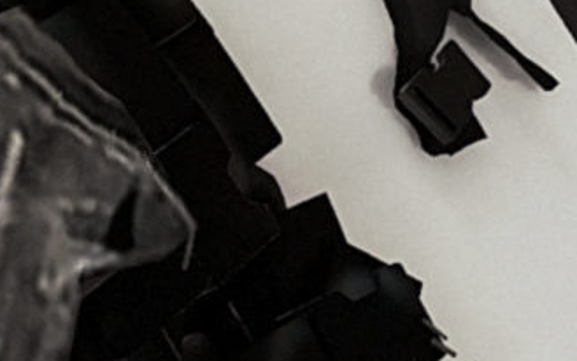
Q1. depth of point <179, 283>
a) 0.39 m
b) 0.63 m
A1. a) 0.39 m

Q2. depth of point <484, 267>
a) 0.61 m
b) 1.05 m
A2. a) 0.61 m

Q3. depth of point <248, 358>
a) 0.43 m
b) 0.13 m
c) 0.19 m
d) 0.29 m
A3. a) 0.43 m

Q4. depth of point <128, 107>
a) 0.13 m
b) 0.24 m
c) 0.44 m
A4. c) 0.44 m

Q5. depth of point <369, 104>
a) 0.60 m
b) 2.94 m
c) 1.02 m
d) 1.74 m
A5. a) 0.60 m

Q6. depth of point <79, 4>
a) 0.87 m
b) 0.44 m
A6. b) 0.44 m

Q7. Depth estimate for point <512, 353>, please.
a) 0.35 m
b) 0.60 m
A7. b) 0.60 m

